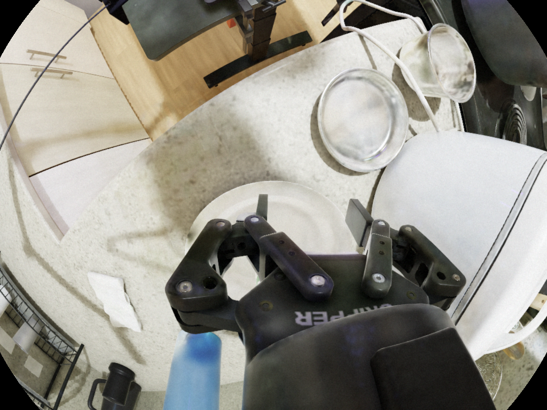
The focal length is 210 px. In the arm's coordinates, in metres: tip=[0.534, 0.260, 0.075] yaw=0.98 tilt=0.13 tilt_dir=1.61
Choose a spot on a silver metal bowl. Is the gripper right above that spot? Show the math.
Silver metal bowl: at (356, 138)
Where the gripper would land: (286, 172)
Gap right in the picture ≈ 0.092 m
Gap up in the picture ≈ 0.052 m
Picture right, in the arm's axes = (cos(yaw), sin(yaw)) = (cos(0.98), sin(0.98)) = (0.557, 0.830)
Picture up, in the arm's axes = (-sin(yaw), cos(yaw)) = (-0.830, 0.557)
Move = gap right × picture right + gap up × picture up = 0.092 × (0.557, 0.830) + 0.052 × (-0.830, 0.557) = (0.008, 0.105) m
Target = tip + move = (0.534, 0.260) + (0.008, 0.105) = (0.542, 0.365) m
Distance to move = √(0.008² + 0.105²) = 0.105 m
Lined up (within 0.02 m)? 0.105 ≥ 0.02, so no
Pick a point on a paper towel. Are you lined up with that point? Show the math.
Paper towel: at (119, 308)
Where the gripper would land: (286, 172)
Gap right in the picture ≈ -0.321 m
Gap up in the picture ≈ -0.270 m
Picture right, in the arm's axes = (cos(yaw), sin(yaw)) = (cos(0.98), sin(0.98)) = (0.557, 0.830)
Picture up, in the arm's axes = (-sin(yaw), cos(yaw)) = (-0.830, 0.557)
Move = gap right × picture right + gap up × picture up = -0.321 × (0.557, 0.830) + (-0.270) × (-0.830, 0.557) = (0.045, -0.417) m
Target = tip + move = (0.534, 0.260) + (0.045, -0.417) = (0.579, -0.157) m
Distance to move = √(0.045² + (-0.417)²) = 0.419 m
Lined up (within 0.02 m)? 0.419 ≥ 0.02, so no
